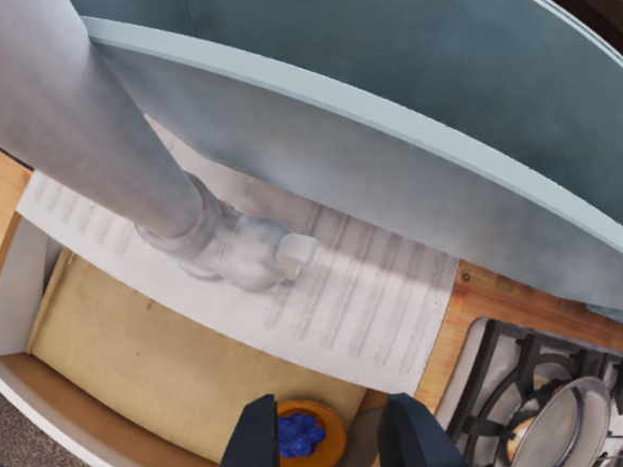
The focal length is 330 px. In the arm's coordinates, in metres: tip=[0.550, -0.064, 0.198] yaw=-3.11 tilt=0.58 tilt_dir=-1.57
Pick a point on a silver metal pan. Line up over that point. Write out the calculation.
Silver metal pan: pixel (569, 408)
Spot straight below the gripper: (307, 357)
Offset right in the picture ~ 0.184 m
Offset up in the picture ~ -0.064 m
Picture right, in the arm's axes = (cos(yaw), sin(yaw)) = (cos(-3.11), sin(-3.11)) = (-1.000, -0.032)
Picture up, in the arm's axes = (-sin(yaw), cos(yaw)) = (0.032, -1.000)
Move = offset right * picture right + offset up * picture up = 0.184 * (-1.000, -0.032) + (-0.064) * (0.032, -1.000) = (-0.186, 0.058) m
New position = tip + move = (0.550, -0.064) + (-0.186, 0.058) = (0.364, -0.006) m
Length of the move = sqrt((-0.186)**2 + 0.058**2) = 0.195 m
Already lined up (within 0.02 m)? 0.195 >= 0.02, so no
